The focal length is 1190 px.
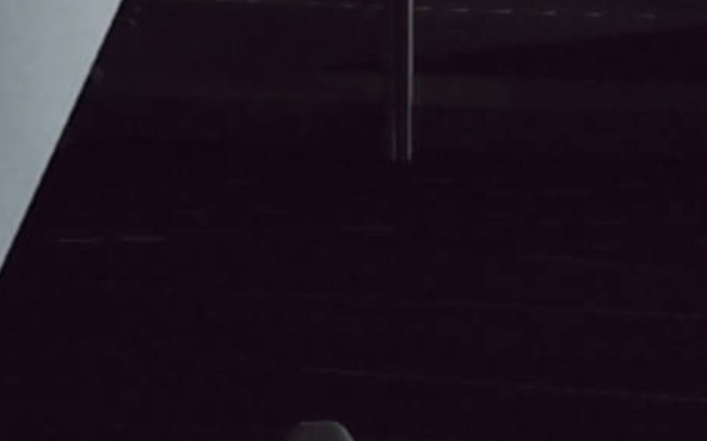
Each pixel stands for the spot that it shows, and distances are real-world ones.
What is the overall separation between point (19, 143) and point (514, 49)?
48.49 inches

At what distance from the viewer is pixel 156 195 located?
6.333 feet

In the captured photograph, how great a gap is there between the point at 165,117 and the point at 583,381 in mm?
731

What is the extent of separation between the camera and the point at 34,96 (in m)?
0.707

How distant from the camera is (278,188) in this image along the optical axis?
6.306 ft

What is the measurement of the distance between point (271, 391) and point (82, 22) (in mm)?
871

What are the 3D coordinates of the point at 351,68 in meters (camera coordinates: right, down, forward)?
(-0.004, -0.241, 1.871)

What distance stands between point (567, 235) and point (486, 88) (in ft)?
0.867

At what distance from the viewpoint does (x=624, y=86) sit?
5.853ft

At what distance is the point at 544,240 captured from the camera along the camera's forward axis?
6.064ft

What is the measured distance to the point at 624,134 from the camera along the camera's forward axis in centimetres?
176.2

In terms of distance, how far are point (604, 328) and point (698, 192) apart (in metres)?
0.386

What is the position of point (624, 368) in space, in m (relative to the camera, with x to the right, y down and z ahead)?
(0.354, 0.192, 1.592)

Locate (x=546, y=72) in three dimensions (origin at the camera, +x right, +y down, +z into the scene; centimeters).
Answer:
(29.2, -22.5, 182.2)

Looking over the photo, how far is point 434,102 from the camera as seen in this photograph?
1.762 metres

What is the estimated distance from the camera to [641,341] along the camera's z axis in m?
1.619

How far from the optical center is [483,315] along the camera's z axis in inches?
64.91
